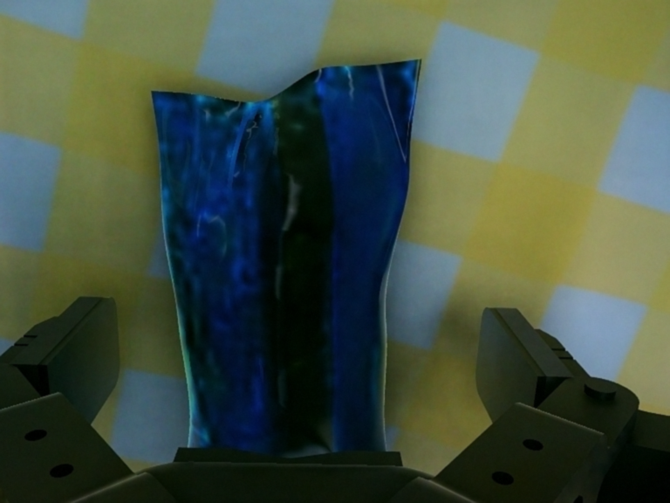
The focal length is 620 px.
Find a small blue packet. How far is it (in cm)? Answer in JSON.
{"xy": [330, 196], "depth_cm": 12.8}
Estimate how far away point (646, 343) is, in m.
0.175
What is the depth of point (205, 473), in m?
0.079
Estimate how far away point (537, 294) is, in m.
0.170
